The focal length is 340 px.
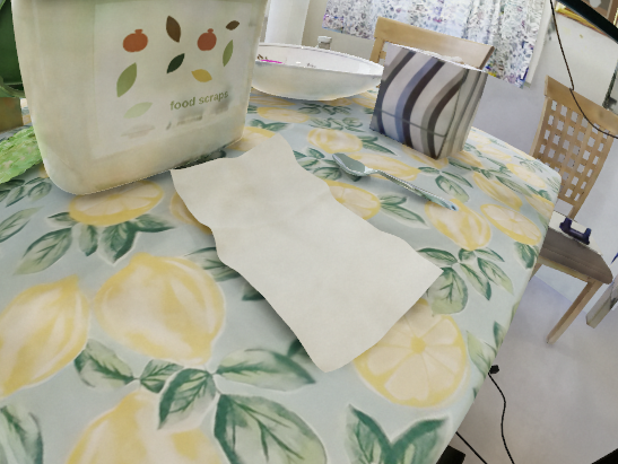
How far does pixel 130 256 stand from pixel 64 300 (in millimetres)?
52

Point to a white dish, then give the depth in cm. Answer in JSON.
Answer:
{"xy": [278, 79], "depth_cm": 48.3}

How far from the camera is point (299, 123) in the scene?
1.476ft

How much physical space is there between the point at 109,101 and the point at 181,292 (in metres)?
0.155

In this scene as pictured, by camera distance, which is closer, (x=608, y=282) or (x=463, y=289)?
(x=463, y=289)

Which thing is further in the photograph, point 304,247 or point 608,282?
point 608,282

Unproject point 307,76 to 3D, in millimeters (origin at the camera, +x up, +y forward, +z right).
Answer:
(229, 471, -1)

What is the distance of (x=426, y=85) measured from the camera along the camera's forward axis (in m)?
0.397

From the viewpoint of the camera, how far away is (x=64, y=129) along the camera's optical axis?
20.3 cm

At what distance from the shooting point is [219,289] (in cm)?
19.1

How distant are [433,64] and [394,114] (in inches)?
3.55

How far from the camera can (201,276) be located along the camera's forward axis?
197 mm

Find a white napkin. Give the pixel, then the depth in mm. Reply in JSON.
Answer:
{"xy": [268, 243], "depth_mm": 229}

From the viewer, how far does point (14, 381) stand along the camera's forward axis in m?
0.114

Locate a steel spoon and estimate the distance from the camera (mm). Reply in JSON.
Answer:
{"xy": [340, 158], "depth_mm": 350}

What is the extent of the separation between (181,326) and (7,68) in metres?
0.390

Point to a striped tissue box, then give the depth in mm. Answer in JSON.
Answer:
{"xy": [449, 95], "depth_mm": 381}

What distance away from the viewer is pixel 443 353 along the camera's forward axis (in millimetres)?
177

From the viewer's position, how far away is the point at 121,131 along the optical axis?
234mm

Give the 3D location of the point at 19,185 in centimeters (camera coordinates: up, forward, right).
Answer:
(5.3, 24.9, -27.8)

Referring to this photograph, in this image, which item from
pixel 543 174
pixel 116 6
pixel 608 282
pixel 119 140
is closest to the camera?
pixel 116 6

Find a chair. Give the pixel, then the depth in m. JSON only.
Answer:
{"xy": [560, 90], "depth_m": 1.068}
